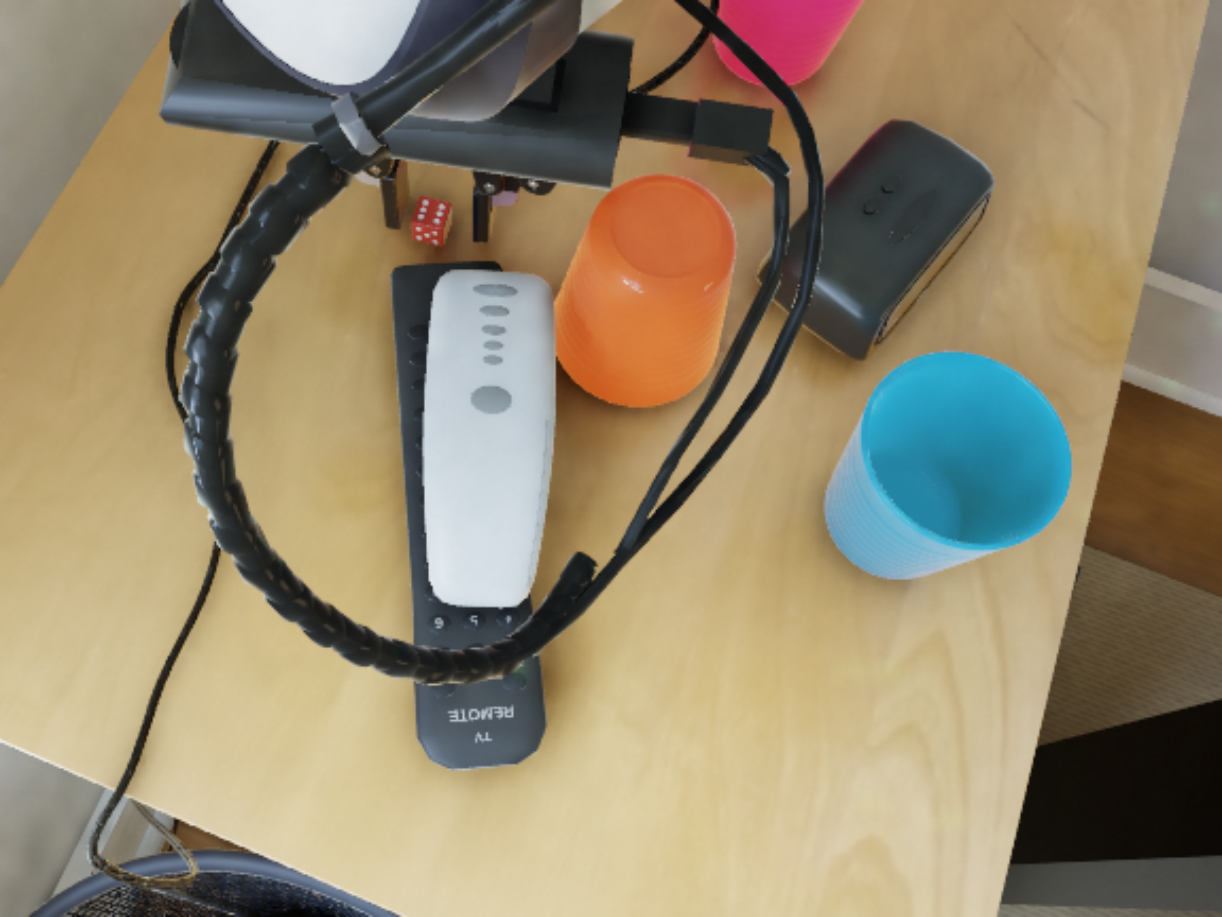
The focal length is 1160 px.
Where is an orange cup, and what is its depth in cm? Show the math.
Pixel: (673, 236)
Edge pixels: (566, 274), (725, 305)
Apparent span = √((725 − 566)² + (305 − 274)²) = 162 px
True span ≈ 6.6 cm
Depth = focal length × true span ÷ apparent span = 1160 × 6.6 ÷ 162 = 47.3 cm
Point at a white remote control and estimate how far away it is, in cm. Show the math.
Pixel: (467, 400)
Edge pixels: (490, 271), (490, 606)
Apparent span = 606 − 271 = 335 px
True span ≈ 13.4 cm
Depth = focal length × true span ÷ apparent span = 1160 × 13.4 ÷ 335 = 46.4 cm
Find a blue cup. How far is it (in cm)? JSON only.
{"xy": [902, 482], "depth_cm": 49.9}
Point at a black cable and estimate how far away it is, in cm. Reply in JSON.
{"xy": [124, 782], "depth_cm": 43.9}
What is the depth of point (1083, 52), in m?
0.590
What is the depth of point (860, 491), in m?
0.427
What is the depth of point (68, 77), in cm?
57.1
